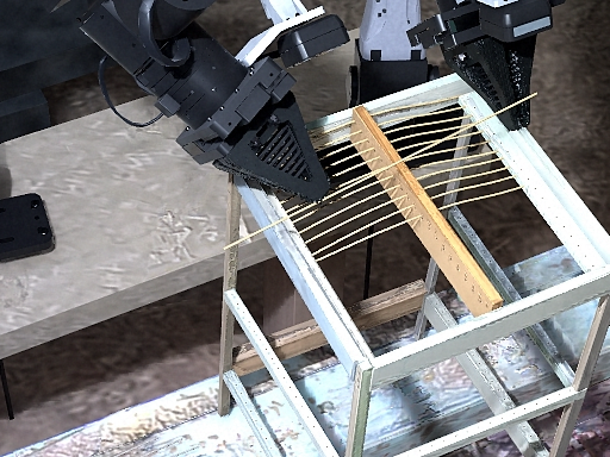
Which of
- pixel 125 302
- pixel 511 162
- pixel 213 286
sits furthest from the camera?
pixel 213 286

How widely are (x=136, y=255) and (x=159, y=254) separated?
0.023 meters

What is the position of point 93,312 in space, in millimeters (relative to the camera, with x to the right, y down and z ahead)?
(-210, 84, 1584)

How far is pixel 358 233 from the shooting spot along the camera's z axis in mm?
2337

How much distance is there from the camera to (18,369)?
6.718 feet

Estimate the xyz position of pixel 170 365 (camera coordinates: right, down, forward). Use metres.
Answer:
(-0.174, 0.178, 2.064)

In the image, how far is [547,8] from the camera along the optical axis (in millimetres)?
1133

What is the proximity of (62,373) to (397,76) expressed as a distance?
2.343ft

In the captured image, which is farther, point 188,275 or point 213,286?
point 213,286

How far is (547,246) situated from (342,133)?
46.51 inches

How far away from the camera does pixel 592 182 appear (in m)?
2.461

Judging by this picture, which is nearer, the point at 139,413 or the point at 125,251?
the point at 139,413

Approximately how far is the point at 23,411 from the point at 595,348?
3.171 feet

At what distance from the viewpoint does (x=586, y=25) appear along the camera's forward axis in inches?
106.47

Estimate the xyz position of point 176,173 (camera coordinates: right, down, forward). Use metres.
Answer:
(-0.135, -0.059, 1.684)

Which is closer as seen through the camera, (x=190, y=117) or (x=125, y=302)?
(x=190, y=117)

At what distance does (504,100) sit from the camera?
47.52 inches

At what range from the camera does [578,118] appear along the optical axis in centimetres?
255.7

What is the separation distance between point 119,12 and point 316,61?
772 millimetres

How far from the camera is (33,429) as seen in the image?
6.426 feet

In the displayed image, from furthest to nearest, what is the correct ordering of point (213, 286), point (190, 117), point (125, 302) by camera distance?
point (213, 286) → point (125, 302) → point (190, 117)

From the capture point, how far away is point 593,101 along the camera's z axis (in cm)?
258.5

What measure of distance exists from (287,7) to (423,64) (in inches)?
16.87
